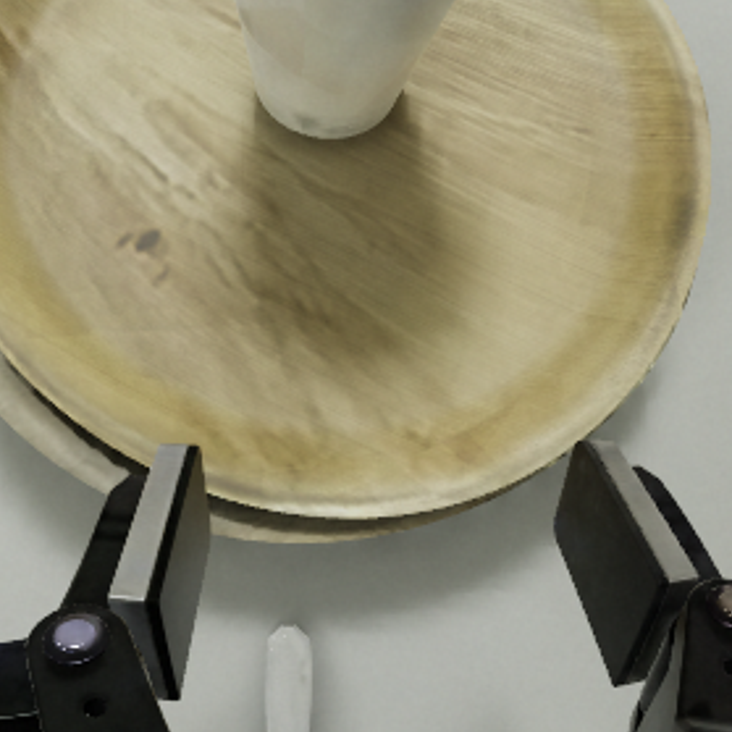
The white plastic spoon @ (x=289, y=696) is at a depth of 19 cm.
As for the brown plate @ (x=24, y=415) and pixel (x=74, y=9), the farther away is pixel (x=74, y=9).
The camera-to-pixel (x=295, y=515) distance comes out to 17 cm.
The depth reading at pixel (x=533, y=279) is 20 cm.
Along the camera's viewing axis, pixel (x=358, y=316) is 20 cm out.
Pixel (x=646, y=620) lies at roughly 8 cm from the camera.
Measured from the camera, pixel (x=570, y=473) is 11 cm away.
